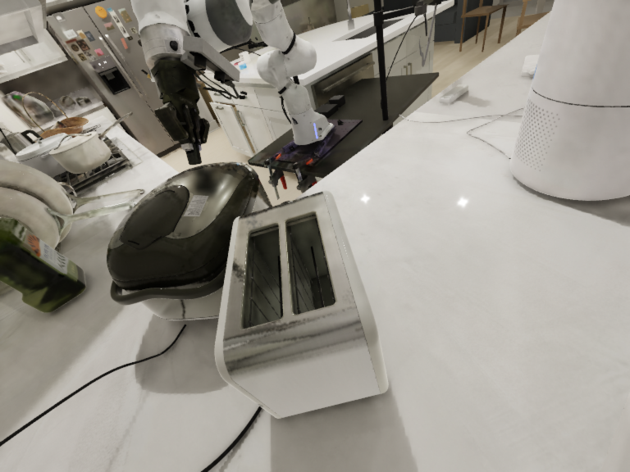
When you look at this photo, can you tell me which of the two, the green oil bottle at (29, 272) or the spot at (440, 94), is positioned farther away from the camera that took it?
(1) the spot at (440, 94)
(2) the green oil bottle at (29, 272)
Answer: (1)
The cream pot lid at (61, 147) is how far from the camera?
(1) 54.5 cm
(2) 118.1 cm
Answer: (2)
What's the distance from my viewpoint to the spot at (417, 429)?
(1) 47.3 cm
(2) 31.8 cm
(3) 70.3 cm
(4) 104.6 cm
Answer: (2)
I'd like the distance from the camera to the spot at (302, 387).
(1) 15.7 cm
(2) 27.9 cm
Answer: (2)
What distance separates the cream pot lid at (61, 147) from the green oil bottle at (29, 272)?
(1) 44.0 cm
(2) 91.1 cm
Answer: (2)
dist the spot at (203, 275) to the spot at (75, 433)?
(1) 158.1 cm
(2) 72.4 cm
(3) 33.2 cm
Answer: (3)
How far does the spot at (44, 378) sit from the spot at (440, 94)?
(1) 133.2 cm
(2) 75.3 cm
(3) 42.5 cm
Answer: (1)
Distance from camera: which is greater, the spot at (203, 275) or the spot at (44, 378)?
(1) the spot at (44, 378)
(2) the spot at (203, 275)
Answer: (1)
